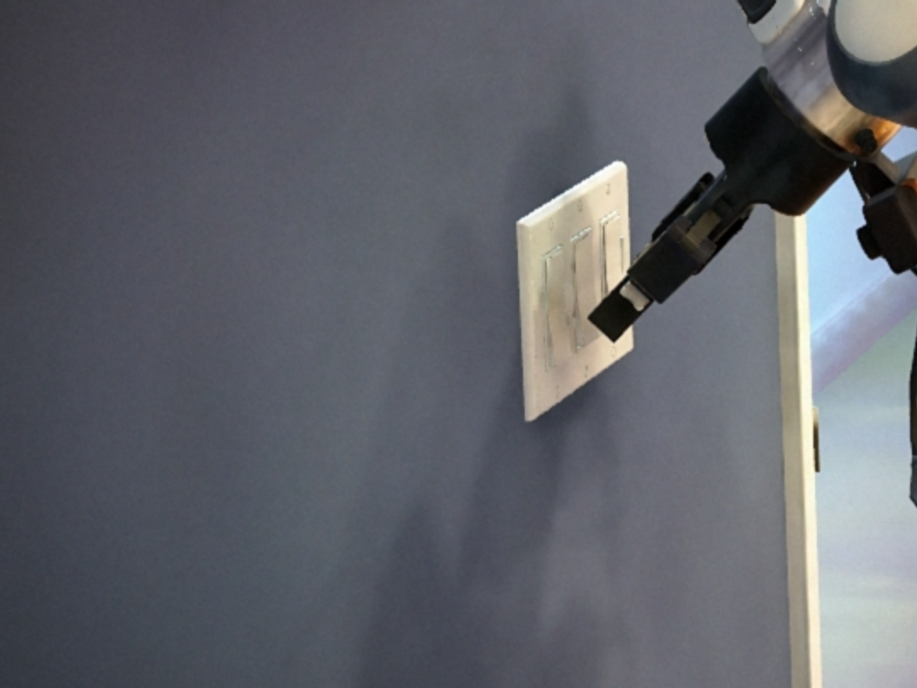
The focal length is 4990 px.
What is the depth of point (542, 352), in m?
2.788
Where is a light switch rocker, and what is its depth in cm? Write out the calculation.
Position in the image: (583, 257)
Opposite edges: (583, 238), (590, 342)
Span in pixels = √((590 − 583)² + (342 − 238)²) = 104 px
Physical span ≈ 6.0 cm
Depth = focal length × physical span ÷ span in pixels = 4990 × 6.0 ÷ 104 = 287.9 cm
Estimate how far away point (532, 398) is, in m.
2.783
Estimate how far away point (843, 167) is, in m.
2.765
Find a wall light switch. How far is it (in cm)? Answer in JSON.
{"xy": [574, 225], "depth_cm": 282.5}
